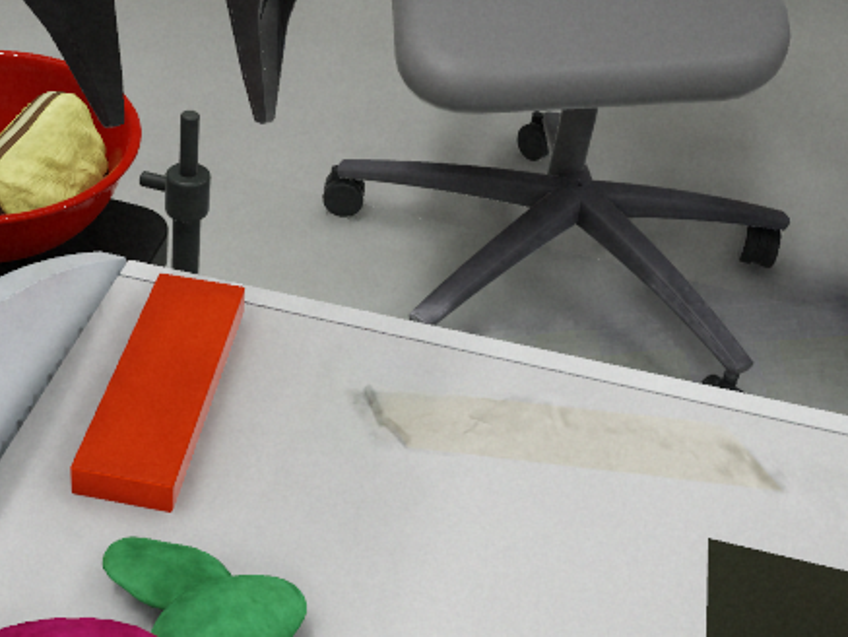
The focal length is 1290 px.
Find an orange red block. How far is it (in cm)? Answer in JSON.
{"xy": [175, 385], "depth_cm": 37.8}
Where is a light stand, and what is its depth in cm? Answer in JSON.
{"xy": [191, 179], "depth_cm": 95.3}
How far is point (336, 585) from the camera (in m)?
0.34
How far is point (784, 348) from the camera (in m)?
1.74
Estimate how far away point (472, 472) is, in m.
0.37
